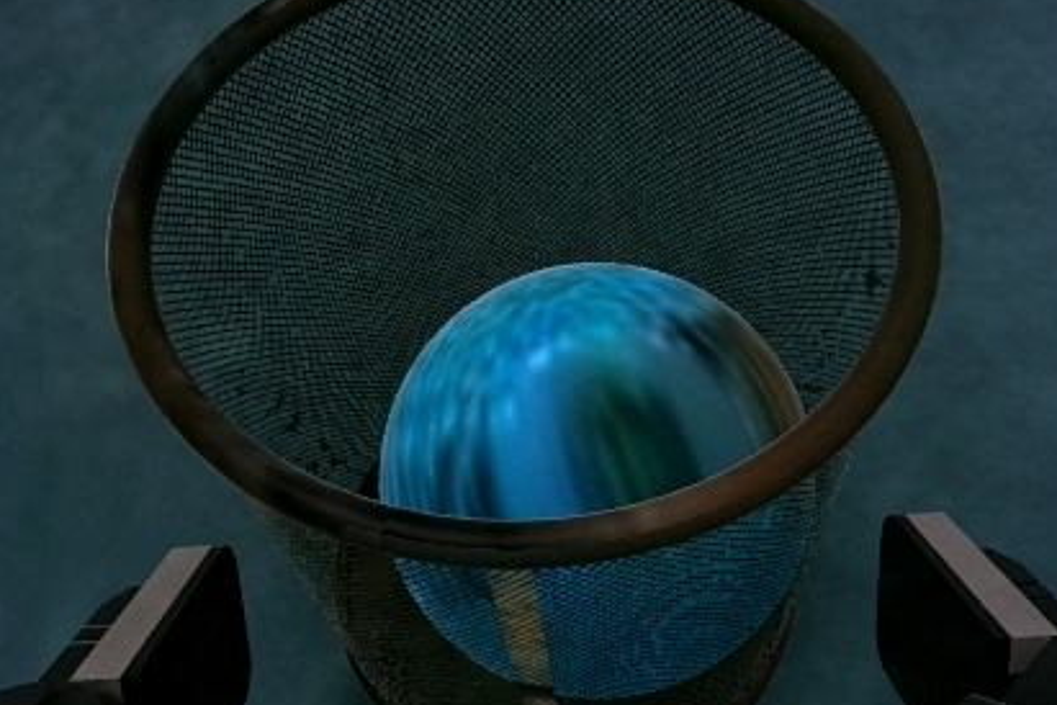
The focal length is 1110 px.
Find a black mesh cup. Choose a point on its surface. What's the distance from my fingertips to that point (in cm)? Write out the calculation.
Where the fingertips would meet: at (559, 577), depth ≈ 15.4 cm
Black mesh cup: at (363, 531), depth ≈ 9.9 cm
Forward = object depth - fingertip depth = 9.9 - 15.4 = -5.5 cm
Right of the fingertips ≈ -1.8 cm
Down from the fingertips ≈ -0.9 cm
Distance = √(forward² + right² + down²) = √((-5.5)² + (-1.8)² + (-0.9)²) = 5.9 cm
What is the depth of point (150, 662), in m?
0.114
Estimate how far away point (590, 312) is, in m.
0.151
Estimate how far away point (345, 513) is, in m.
0.100
